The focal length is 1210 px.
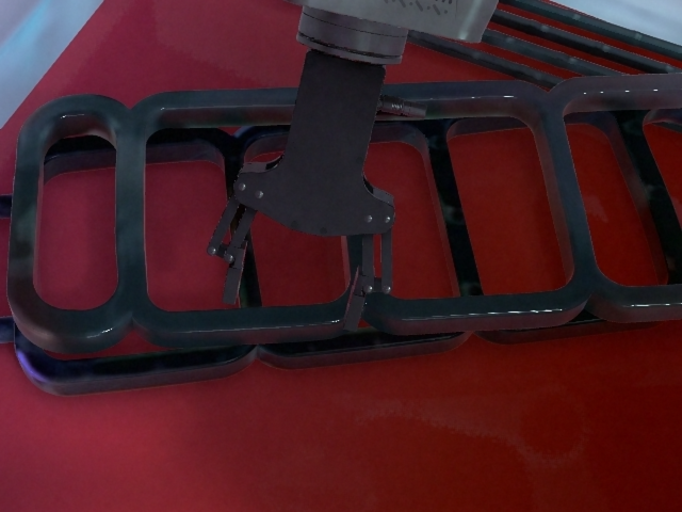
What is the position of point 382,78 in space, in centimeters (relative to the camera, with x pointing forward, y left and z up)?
(62.5, -2.1, 9.2)

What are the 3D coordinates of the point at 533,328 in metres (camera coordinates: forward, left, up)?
(0.748, -0.119, -0.045)

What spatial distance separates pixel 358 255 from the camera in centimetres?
74.1

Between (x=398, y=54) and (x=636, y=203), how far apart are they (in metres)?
0.279

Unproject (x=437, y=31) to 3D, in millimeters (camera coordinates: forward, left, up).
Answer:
(531, -42, 99)

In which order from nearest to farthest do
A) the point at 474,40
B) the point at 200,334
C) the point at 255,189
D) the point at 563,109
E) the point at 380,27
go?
the point at 474,40
the point at 380,27
the point at 255,189
the point at 200,334
the point at 563,109

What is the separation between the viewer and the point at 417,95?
81.0 centimetres

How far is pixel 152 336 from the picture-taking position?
71.4 cm

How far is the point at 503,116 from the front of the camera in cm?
84.4

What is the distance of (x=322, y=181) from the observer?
2.108ft

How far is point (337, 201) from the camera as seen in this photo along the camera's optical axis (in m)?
0.646

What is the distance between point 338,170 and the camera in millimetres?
640

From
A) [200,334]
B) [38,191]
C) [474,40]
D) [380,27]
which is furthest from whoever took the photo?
[38,191]

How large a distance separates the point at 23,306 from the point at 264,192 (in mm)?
170

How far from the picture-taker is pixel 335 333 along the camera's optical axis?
0.729m

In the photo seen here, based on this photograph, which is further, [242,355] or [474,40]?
[242,355]

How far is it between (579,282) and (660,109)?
0.186 metres

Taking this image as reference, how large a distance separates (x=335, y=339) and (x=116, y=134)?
7.73 inches

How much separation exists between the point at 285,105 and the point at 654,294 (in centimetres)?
26.8

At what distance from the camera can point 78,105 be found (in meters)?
0.788

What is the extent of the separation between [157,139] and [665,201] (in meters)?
0.343

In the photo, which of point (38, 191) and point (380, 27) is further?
point (38, 191)

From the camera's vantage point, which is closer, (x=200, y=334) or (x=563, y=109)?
(x=200, y=334)
